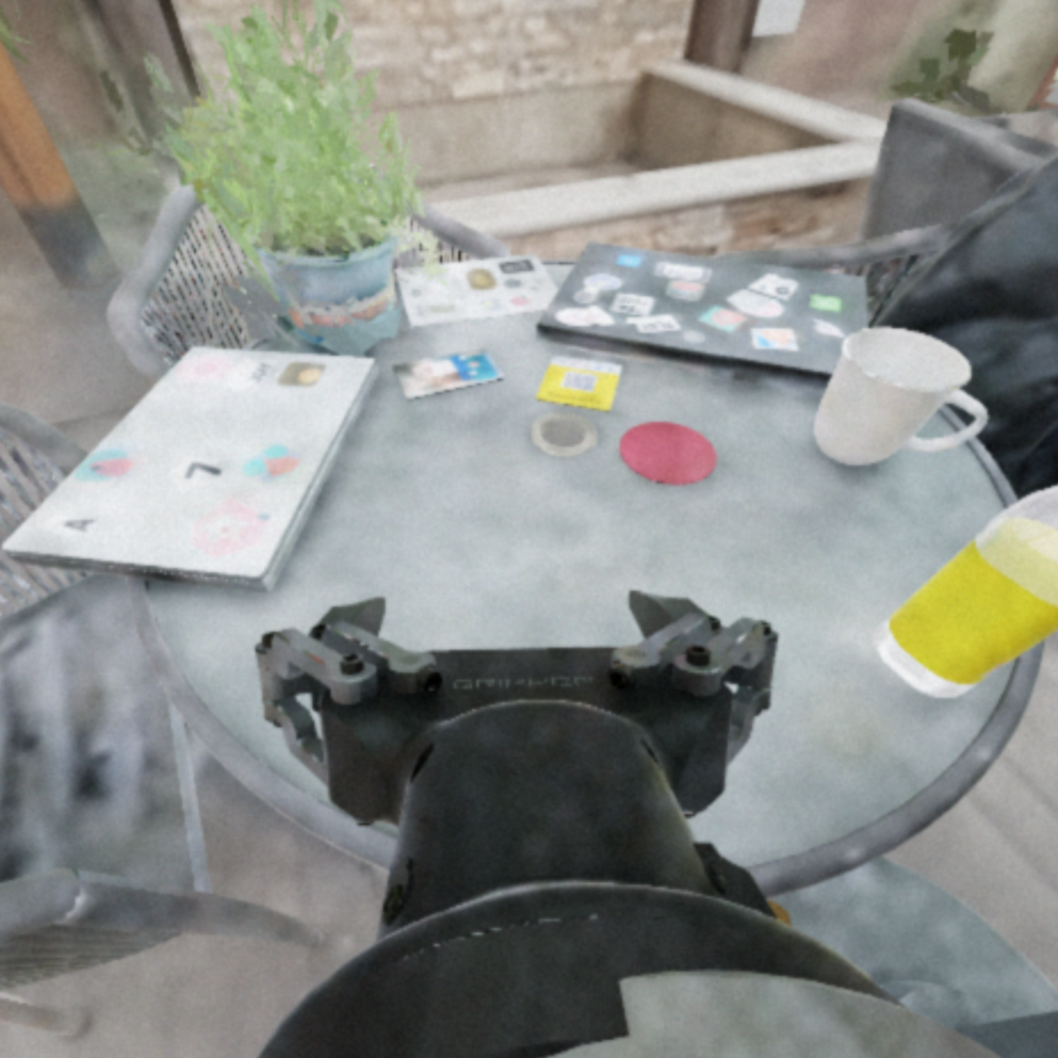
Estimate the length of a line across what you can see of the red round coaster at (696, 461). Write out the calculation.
True span ≈ 9.2 cm
Edge pixels: (620, 453), (715, 453)
Span in the image = 715 - 620 = 95 px
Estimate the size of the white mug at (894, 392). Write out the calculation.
True span ≈ 11.1 cm
Edge pixels: (882, 328), (905, 451)
Span in the image = √((905 - 882)² + (451 - 328)²) = 125 px
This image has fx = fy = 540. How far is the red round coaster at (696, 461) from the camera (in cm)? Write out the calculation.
Distance from the camera = focal length × true span / span in the image = 540 × 9.2 / 95 = 52.3 cm
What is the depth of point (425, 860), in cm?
6.7
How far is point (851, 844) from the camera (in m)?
0.304
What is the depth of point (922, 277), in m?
0.705
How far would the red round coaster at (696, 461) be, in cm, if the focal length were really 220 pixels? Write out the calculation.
Distance from the camera = focal length × true span / span in the image = 220 × 9.2 / 95 = 21.3 cm
